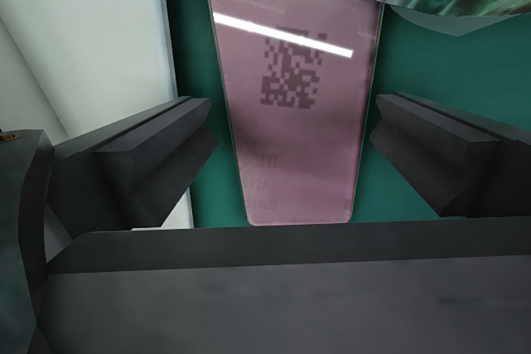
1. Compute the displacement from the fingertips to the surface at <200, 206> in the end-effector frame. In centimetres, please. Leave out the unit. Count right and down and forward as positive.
[-6.0, +6.1, +0.6]
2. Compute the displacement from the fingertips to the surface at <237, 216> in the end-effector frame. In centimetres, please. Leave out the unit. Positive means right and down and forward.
[-3.8, +7.0, +0.6]
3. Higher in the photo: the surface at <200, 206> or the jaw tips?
the jaw tips
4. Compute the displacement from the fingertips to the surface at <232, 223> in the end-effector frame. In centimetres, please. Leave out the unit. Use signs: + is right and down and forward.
[-4.2, +7.5, +0.6]
